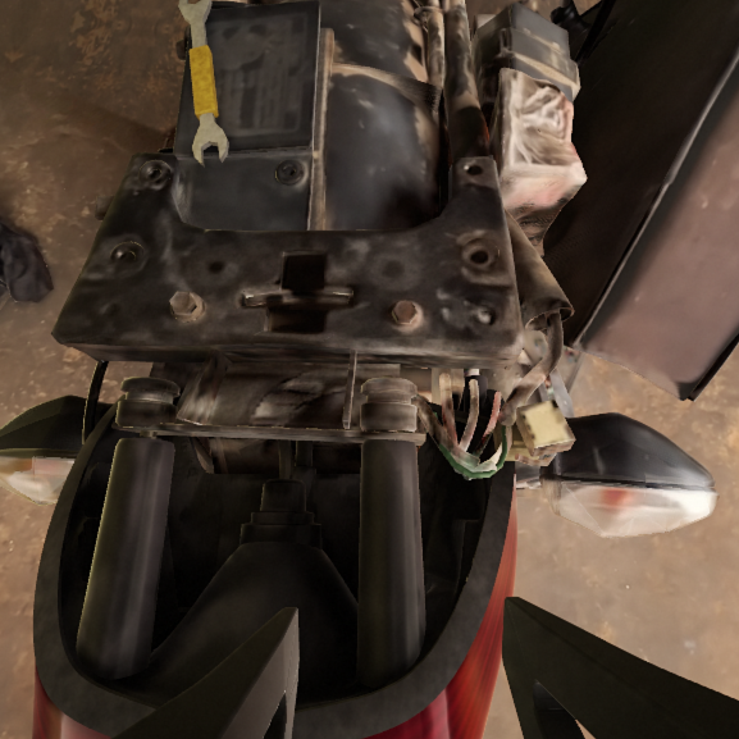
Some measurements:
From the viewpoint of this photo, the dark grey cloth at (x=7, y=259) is 1.009 meters away.
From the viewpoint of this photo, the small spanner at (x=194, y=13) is 0.258 meters away.
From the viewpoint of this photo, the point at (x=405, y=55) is 0.297 meters away.
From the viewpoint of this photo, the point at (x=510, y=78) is 0.248 meters away.
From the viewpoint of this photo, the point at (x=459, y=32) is 0.314 meters away.
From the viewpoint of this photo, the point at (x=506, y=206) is 0.270 meters away.
